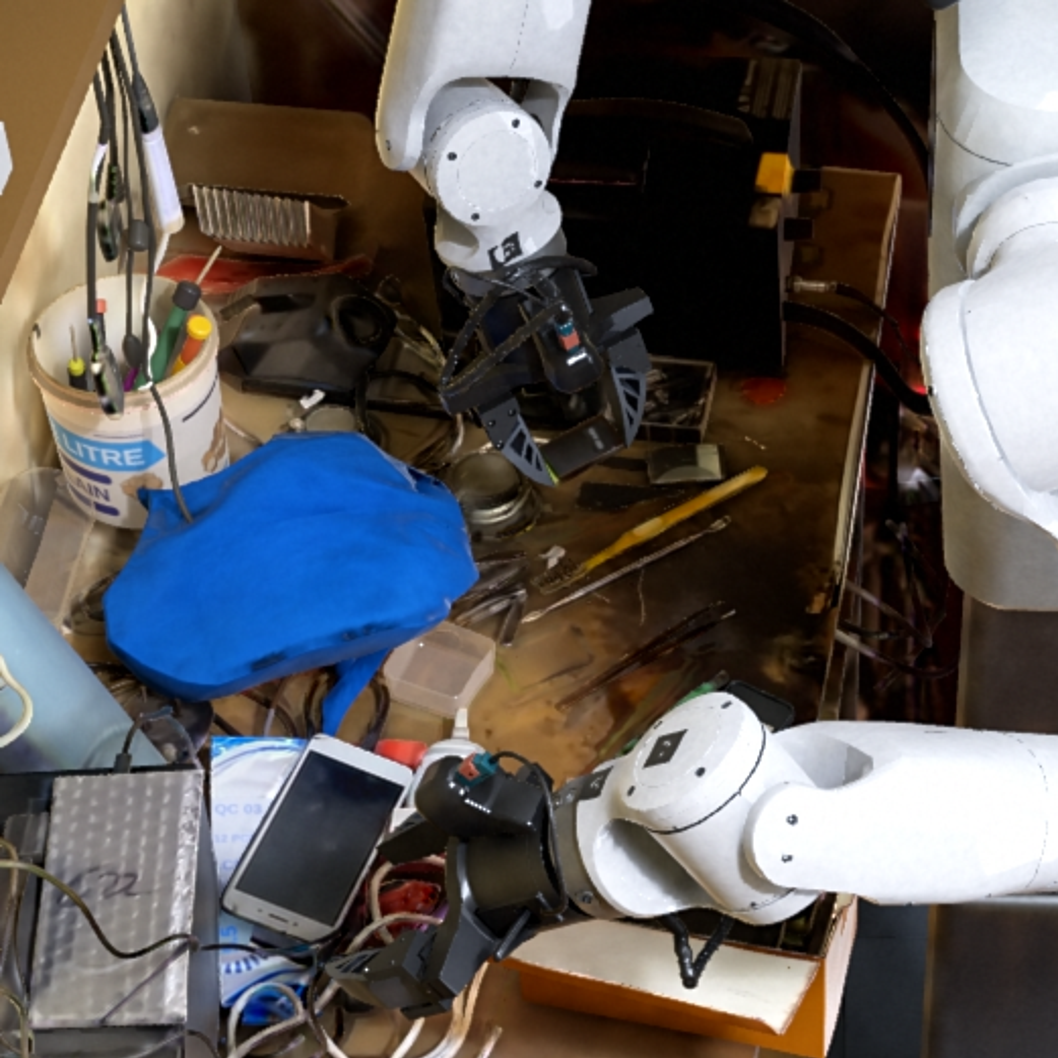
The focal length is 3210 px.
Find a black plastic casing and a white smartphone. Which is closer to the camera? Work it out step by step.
Black plastic casing: at (260, 329), depth ≈ 229.7 cm
White smartphone: at (297, 882), depth ≈ 199.5 cm
Compare the depths: 199.5 < 229.7
Answer: white smartphone
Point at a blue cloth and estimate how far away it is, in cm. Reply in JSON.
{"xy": [197, 600], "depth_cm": 207.9}
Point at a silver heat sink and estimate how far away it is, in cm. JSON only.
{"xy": [293, 224], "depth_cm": 236.2}
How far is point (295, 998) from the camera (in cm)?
193.5
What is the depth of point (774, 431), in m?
2.300
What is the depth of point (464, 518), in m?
2.218
